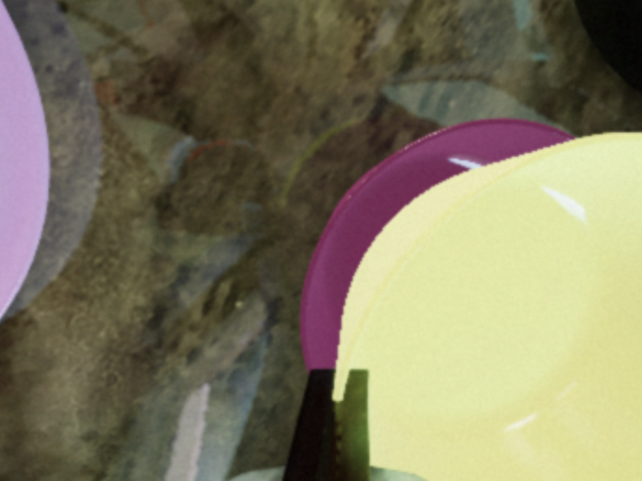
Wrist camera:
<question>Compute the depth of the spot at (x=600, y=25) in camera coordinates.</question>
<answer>About 5.9in</answer>
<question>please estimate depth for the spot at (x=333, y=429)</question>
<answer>About 3.0in</answer>
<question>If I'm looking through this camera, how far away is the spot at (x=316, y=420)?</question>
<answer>About 3.1in</answer>
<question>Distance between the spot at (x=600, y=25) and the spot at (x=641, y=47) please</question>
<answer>About 0.7in</answer>
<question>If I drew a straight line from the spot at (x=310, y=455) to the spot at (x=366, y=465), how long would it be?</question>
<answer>About 0.4in</answer>
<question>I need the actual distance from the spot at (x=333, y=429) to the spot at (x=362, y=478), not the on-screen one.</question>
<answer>About 0.4in</answer>
